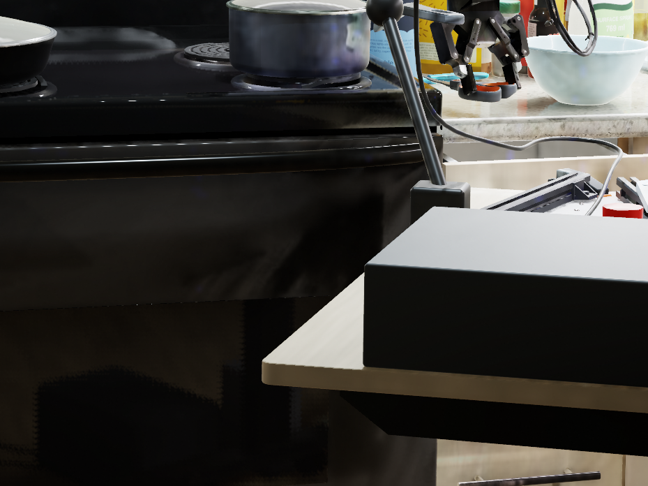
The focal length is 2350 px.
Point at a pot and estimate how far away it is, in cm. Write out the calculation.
Pixel: (322, 47)
Edge pixels: (229, 41), (369, 46)
Apparent span = √((369 − 229)² + (46 − 41)²) = 140 px
Physical span ≈ 18.3 cm
Depth = focal length × physical span / apparent span = 2350 × 18.3 / 140 = 307.2 cm
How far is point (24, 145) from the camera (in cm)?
287.7
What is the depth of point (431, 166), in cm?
257.3
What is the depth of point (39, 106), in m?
2.863
